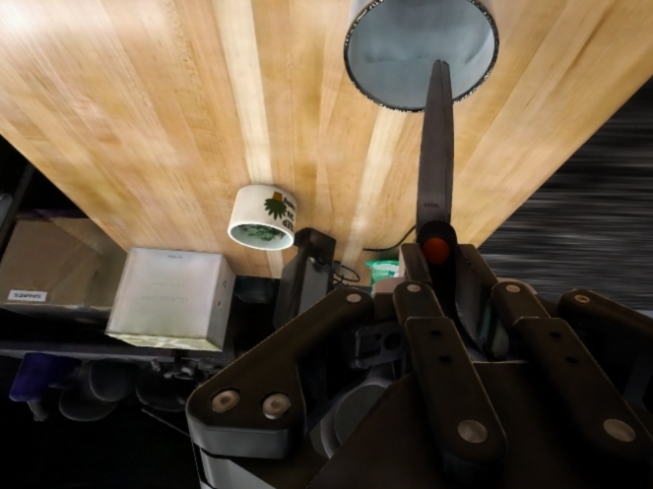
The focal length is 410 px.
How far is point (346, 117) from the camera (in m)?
0.384
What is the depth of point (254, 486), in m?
0.076
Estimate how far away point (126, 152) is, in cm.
45.2
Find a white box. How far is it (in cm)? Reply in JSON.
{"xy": [147, 314], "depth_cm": 67.1}
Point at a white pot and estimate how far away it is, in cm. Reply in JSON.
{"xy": [266, 217], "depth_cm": 48.0}
